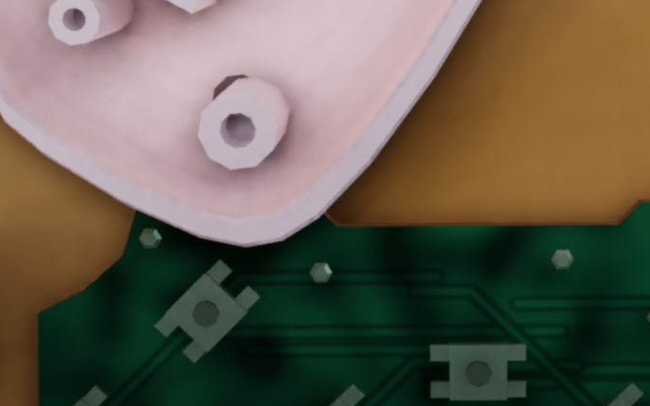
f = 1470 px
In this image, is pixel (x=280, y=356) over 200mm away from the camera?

No

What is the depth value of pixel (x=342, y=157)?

The range from the camera to pixel (x=342, y=157) is 108mm.

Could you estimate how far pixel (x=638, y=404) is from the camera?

From the viewpoint of this photo, pixel (x=638, y=404) is 123mm away.

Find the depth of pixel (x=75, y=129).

From the viewpoint of this photo, pixel (x=75, y=129) is 113mm away.

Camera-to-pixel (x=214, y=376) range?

From where the picture was taken, pixel (x=214, y=376) is about 125mm away.

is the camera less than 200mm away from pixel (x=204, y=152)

Yes

